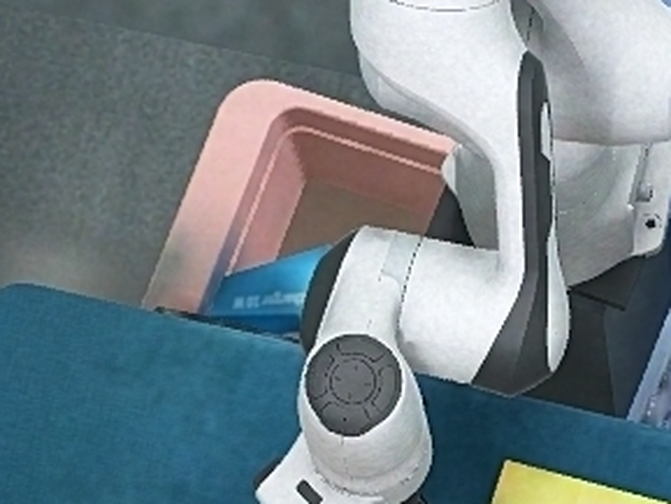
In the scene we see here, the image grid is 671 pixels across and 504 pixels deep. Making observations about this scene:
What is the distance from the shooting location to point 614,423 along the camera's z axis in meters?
4.531

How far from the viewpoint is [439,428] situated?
454.1 cm

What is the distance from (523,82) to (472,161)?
1.648 ft

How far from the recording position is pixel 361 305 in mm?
4063

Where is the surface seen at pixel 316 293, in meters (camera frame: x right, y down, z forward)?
(-0.013, 0.030, 4.099)

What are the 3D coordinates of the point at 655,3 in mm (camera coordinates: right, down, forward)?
(235, -182, 4228)

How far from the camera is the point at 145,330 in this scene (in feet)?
15.049

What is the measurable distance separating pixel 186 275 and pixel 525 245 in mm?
1082

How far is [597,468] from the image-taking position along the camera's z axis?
4.521 m

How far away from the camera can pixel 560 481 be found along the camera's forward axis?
451.5 cm

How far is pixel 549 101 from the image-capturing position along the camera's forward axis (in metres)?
4.045

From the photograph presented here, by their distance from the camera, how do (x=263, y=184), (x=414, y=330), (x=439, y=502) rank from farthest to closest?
(x=263, y=184) > (x=439, y=502) > (x=414, y=330)

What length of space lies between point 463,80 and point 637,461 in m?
0.624

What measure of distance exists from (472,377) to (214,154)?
1.068 metres

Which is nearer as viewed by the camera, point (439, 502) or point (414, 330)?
point (414, 330)

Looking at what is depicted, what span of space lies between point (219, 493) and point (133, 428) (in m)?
0.088

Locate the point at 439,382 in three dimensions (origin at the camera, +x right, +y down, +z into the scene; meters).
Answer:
(0.083, 0.103, 4.553)

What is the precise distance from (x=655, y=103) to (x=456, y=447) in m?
0.437

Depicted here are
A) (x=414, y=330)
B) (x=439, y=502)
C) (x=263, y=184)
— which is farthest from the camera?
(x=263, y=184)

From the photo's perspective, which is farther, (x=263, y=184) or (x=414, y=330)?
(x=263, y=184)

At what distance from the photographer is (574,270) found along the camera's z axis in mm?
4541

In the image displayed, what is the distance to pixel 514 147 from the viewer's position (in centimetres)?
401.4
